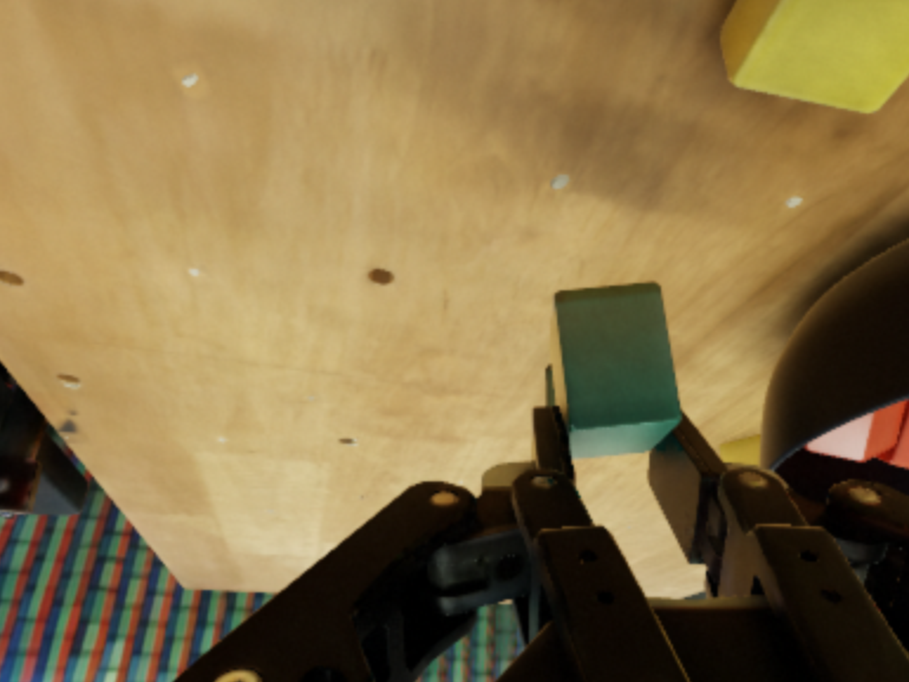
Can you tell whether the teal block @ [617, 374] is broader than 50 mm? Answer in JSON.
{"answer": false}

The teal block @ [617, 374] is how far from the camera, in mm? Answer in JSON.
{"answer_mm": 143}

